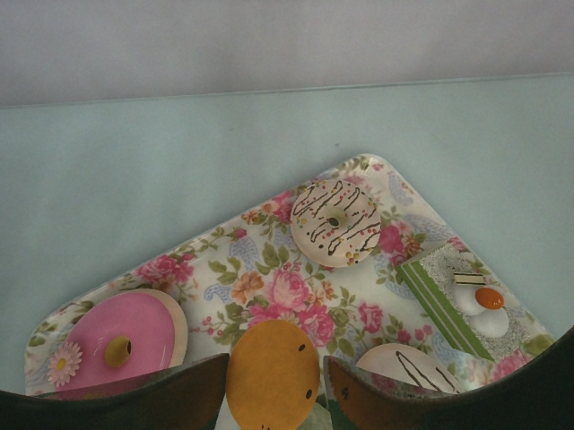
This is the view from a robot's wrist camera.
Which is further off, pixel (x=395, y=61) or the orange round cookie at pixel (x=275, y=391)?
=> Pixel (x=395, y=61) is further.
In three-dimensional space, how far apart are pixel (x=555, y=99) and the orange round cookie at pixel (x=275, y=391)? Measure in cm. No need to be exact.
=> My estimate is 42 cm.
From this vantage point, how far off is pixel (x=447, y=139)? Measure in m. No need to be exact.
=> Pixel (x=447, y=139) sits about 0.21 m away.
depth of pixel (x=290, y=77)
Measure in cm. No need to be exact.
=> The camera is 23 cm from pixel (x=290, y=77).
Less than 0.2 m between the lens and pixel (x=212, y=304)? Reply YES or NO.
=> YES
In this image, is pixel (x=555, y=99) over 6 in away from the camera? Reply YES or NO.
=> YES
